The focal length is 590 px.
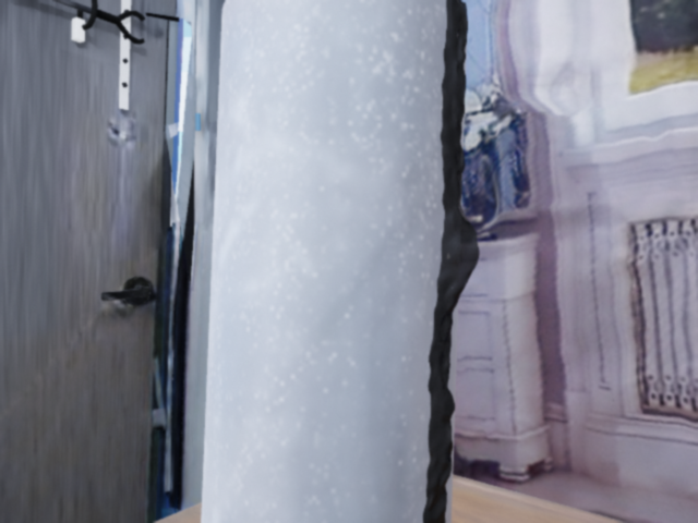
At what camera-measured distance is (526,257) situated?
64.5cm

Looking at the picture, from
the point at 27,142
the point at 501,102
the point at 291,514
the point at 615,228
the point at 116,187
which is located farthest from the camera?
the point at 116,187

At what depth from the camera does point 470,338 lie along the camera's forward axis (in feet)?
2.252

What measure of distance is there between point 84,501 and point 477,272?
1.547m

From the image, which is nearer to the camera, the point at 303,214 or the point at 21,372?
the point at 303,214

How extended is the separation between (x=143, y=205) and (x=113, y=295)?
0.308 metres

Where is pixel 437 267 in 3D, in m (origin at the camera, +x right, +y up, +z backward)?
(0.014, -0.001, -0.096)

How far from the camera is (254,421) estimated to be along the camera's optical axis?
91 mm

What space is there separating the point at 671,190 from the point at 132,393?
1.678m

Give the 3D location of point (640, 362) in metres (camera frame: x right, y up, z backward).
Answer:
(0.285, -0.099, -0.582)

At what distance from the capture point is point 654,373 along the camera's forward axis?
575 millimetres

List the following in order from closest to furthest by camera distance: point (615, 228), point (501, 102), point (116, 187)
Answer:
point (615, 228), point (501, 102), point (116, 187)

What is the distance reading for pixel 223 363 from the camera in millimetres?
97

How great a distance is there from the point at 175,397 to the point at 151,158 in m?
0.766

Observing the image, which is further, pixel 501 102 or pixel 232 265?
pixel 501 102

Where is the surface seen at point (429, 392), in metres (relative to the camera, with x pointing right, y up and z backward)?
(0.013, -0.021, -0.095)

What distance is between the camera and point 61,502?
5.486 feet

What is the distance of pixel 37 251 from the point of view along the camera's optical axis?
1589 millimetres

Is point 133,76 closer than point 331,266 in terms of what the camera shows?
No

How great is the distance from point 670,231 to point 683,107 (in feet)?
0.375

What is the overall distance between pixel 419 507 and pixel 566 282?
22.22 inches

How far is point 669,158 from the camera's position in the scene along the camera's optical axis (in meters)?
0.553

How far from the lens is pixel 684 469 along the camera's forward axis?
1.845 ft
